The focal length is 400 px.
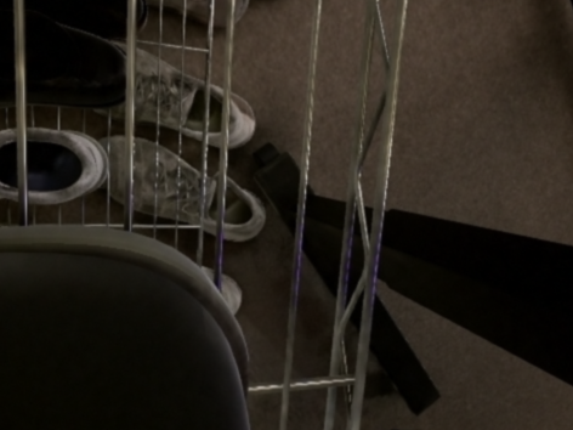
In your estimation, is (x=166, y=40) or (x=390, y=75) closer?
(x=390, y=75)

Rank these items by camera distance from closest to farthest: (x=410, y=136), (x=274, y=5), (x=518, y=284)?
(x=518, y=284) < (x=274, y=5) < (x=410, y=136)

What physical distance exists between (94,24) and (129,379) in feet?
1.673

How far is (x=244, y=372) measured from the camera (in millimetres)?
114

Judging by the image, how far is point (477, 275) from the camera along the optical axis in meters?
0.309

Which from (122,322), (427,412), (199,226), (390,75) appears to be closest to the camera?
(122,322)

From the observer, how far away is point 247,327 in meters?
0.769

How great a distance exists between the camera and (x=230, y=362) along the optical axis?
0.304 feet

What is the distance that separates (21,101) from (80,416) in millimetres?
102

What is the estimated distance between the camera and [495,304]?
304 millimetres

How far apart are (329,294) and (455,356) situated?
383 millimetres

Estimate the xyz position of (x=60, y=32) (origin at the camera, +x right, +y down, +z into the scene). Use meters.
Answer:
(-0.224, -0.180, 0.386)

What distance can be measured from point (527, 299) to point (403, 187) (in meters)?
0.600

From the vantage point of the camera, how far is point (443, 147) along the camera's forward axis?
2.866ft

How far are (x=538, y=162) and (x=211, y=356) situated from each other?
1079mm

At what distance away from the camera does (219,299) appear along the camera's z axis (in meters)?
0.110

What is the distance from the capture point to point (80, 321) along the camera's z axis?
0.201ft

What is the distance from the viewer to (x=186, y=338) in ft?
0.256

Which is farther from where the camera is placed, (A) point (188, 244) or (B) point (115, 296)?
(A) point (188, 244)

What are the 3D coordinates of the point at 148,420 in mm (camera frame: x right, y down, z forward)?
(-19, 28, 52)

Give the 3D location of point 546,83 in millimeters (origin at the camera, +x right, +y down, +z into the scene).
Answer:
(580, -292, 947)

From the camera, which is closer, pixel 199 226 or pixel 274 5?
pixel 199 226

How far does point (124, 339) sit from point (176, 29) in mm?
699
